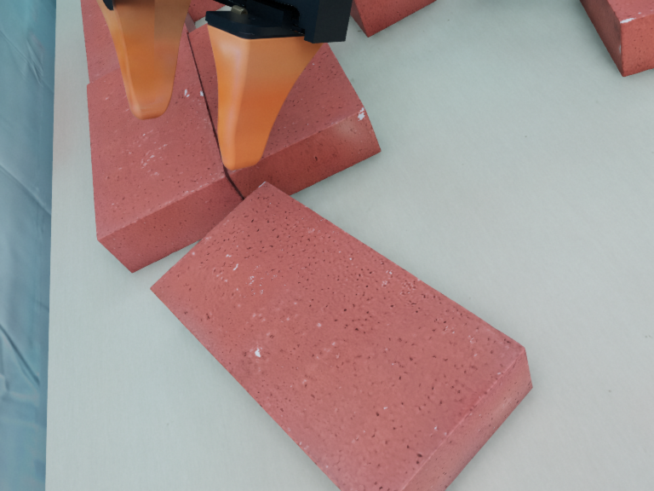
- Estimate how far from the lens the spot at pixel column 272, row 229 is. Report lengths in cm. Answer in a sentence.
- The estimated depth of the spot at pixel column 272, row 229 from the camera is 45.3 centimetres.
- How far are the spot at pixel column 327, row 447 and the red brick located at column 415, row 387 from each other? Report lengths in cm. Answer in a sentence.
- Between the spot at pixel column 327, row 447 and the red brick located at column 415, row 387, the distance is 5.7 centimetres.
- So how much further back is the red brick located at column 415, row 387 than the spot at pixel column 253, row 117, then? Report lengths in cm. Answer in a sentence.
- The range offset of the red brick located at column 415, row 387 beyond the spot at pixel column 253, row 117 is 5.1 centimetres.
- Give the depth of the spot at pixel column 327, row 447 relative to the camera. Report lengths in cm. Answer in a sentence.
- Seen from the camera, the spot at pixel column 327, row 447 lies at a depth of 34.3 centimetres.
